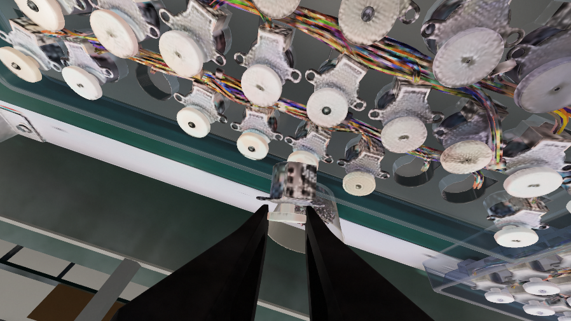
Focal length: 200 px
Query: Quick one: depth of the aluminium rail at x=173, y=175? Tell me briefly.
Result: Roughly 24.5 cm from the viewpoint.
Query: how about the white component at x=513, y=227, is it farther than 32 cm from the camera
Result: No
Query: Is the spot at pixel x=84, y=47 further away from the camera than the stepper motor at x=287, y=193?
Result: Yes
Query: Is the spot at pixel x=386, y=117 set back farther from the camera than the spot at pixel x=109, y=75?
Result: No
Query: Give me the direct distance from the stepper motor at x=287, y=193 to the white component at x=513, y=227. Tell me briefly.
Result: 17.4 cm or so.
Query: From the camera, how far is the spot at pixel x=556, y=90? Tell me briefly.
Result: Close to 7.3 cm.
Query: How much is the distance from the spot at pixel x=556, y=90 to the spot at pixel x=352, y=101? Tell me briefly.
Result: Straight line: 7.8 cm.
Query: The spot at pixel x=84, y=47 is how far from the aluminium rail at x=173, y=175? Tell me briefly.
Result: Looks like 14.8 cm.
